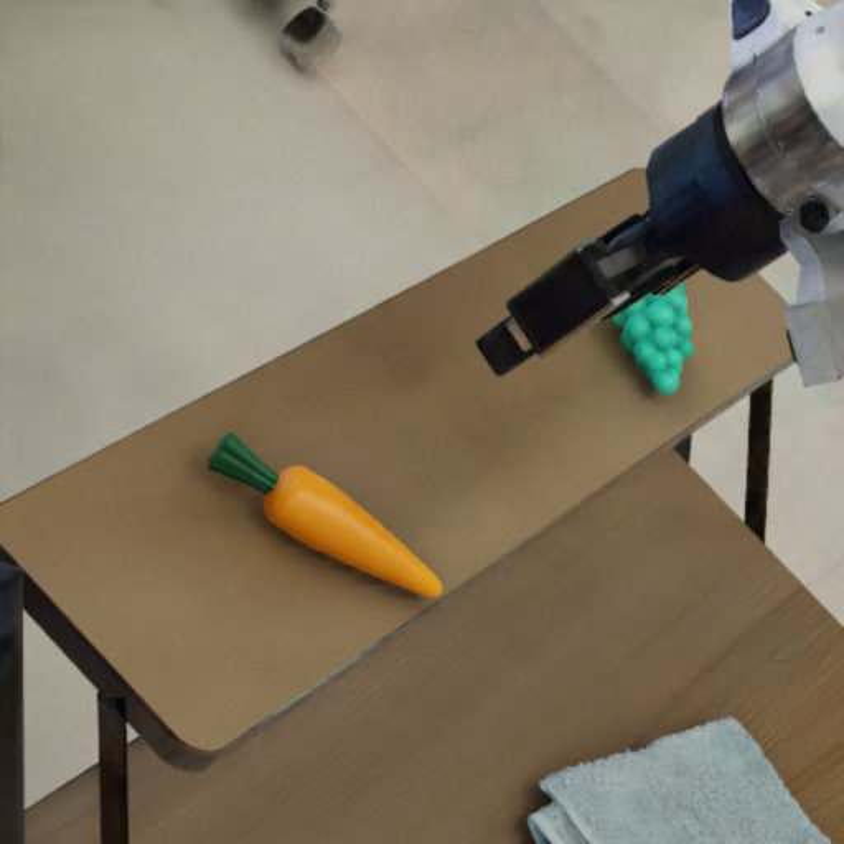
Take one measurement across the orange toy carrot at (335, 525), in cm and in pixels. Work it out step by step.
True span: about 12.9 cm
Edge pixels: (216, 446), (439, 595)
Span in the image = sqrt((439 - 216)^2 + (595 - 446)^2) = 268 px
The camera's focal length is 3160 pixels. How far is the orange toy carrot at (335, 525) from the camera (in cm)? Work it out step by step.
Depth = focal length * true span / span in the image = 3160 * 12.9 / 268 = 152.1 cm
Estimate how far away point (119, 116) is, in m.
3.04
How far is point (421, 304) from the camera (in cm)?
165.7
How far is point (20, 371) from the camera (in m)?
2.73
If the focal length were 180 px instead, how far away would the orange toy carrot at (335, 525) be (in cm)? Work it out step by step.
Depth = focal length * true span / span in the image = 180 * 12.9 / 268 = 8.7 cm
